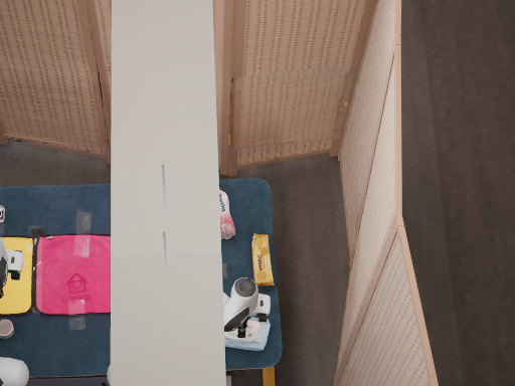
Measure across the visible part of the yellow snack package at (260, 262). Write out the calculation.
Physical span ≈ 19.3 cm
Opposite edges: (257, 234), (264, 285)
Apparent span = √((264 - 257)² + (285 - 234)²) = 51 px
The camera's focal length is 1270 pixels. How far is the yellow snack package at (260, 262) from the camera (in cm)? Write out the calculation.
Depth = focal length × physical span / apparent span = 1270 × 19.3 / 51 = 480.6 cm
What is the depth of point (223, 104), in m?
4.849
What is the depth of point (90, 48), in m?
4.543
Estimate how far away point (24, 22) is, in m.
4.474
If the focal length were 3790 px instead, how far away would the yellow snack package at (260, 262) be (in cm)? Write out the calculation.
Depth = focal length × physical span / apparent span = 3790 × 19.3 / 51 = 1434.3 cm
